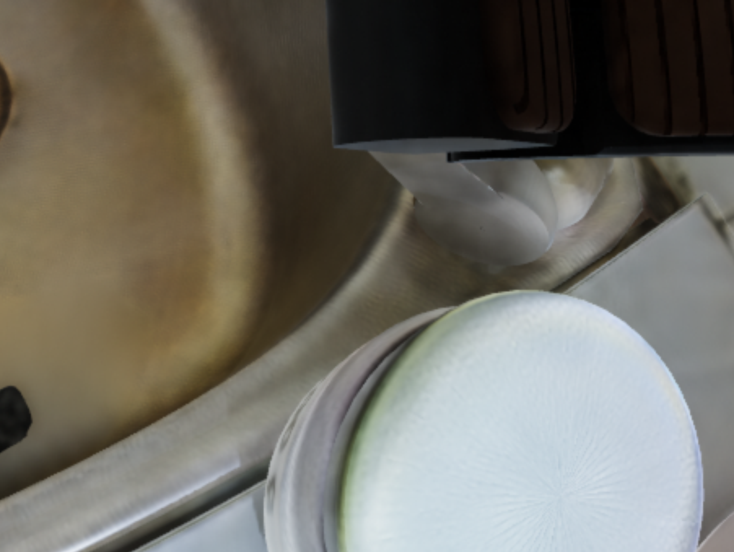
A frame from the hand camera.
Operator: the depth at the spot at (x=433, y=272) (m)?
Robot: 0.204 m from the camera.
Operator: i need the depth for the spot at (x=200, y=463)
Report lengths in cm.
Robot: Roughly 15.8 cm.
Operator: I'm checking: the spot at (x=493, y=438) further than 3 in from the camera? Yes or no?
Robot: yes
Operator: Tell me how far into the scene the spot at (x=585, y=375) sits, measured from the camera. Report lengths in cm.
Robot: Around 11.7 cm.
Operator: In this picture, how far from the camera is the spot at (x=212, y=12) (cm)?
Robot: Around 39.7 cm.
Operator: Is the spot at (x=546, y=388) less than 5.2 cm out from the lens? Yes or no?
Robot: no
